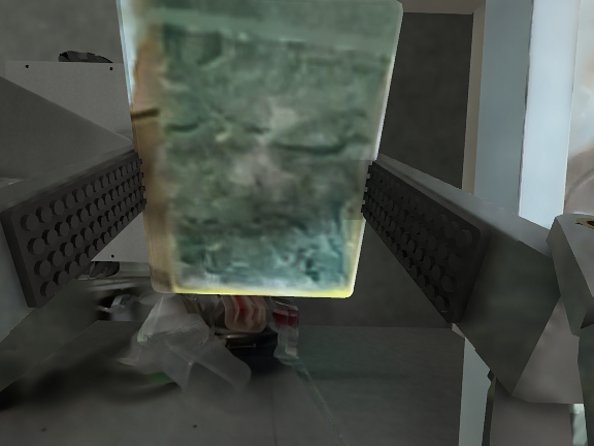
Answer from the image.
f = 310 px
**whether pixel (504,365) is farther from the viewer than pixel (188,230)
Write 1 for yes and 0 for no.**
0

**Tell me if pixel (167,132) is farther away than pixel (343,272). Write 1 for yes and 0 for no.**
0

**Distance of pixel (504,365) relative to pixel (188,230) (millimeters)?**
About 96 mm

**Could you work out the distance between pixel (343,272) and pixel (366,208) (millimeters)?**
About 29 mm

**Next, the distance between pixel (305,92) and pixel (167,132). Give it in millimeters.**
About 46 mm

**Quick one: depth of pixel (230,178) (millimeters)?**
About 105 mm

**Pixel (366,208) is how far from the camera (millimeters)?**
About 111 mm

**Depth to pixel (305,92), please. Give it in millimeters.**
About 98 mm

